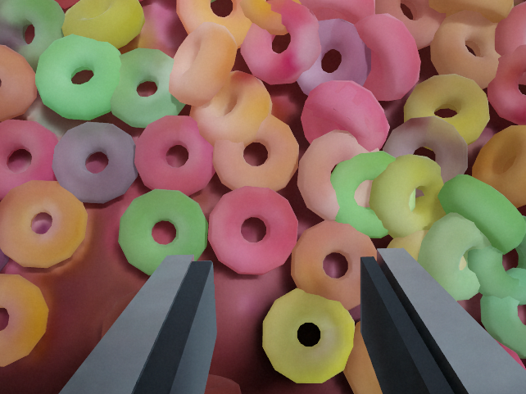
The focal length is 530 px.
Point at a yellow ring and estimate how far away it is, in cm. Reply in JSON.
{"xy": [316, 364], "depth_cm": 9.7}
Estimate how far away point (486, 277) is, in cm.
10.0
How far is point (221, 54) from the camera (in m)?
0.10
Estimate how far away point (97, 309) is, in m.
0.11
